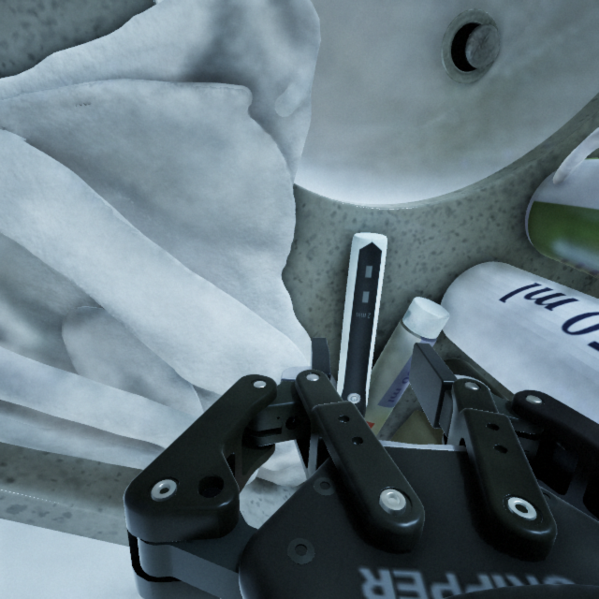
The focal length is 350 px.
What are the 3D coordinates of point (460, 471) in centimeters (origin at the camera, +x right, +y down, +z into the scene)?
(4.0, 4.3, 8.7)

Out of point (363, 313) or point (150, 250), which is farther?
point (363, 313)

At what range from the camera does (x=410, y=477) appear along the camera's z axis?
0.085 meters

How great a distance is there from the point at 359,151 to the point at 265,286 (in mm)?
194

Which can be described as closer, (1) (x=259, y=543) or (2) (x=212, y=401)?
(1) (x=259, y=543)

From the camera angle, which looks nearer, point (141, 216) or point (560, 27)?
point (141, 216)

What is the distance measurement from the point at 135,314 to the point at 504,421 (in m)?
0.167

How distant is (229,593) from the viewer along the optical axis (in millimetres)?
70

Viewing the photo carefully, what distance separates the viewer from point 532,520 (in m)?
0.068

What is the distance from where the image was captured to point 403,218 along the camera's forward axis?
0.823ft

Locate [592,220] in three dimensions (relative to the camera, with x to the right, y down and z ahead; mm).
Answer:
(175, -47, 209)

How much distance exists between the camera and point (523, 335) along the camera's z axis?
19.7 centimetres

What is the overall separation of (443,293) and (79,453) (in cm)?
26.7

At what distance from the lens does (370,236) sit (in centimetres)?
23.5

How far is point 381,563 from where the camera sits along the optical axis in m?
0.064

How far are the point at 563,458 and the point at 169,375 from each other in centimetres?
21.3

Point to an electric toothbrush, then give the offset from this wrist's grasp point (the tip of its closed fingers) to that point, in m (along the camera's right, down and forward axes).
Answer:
(368, 289), offset (0.014, -0.035, 0.068)

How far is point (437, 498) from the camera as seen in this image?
0.079 metres
